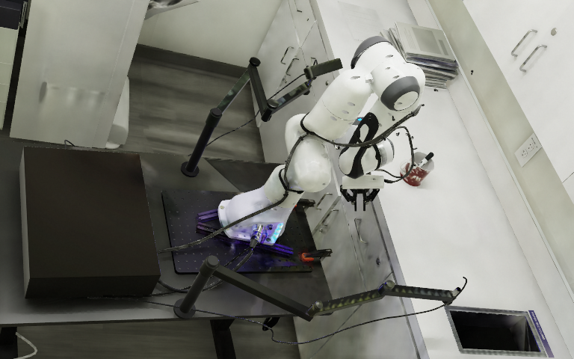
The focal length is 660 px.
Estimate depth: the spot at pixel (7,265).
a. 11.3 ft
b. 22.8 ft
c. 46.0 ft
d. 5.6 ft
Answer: d
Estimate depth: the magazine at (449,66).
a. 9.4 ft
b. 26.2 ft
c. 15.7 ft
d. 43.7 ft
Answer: a
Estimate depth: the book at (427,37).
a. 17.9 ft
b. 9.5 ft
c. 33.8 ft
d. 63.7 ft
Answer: b
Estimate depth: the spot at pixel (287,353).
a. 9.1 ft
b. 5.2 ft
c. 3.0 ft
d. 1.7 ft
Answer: a
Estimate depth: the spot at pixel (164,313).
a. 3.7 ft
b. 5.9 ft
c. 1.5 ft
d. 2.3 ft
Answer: b
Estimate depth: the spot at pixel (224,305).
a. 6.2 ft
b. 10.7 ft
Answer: a
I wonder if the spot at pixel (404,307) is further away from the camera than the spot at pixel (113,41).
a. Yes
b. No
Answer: b
